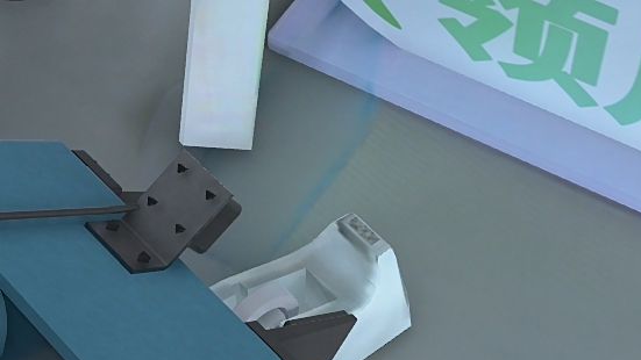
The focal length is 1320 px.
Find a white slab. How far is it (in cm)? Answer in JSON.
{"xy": [216, 58], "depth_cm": 64.4}
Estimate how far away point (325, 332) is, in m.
0.52
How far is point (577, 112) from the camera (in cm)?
71.8
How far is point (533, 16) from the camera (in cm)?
67.6
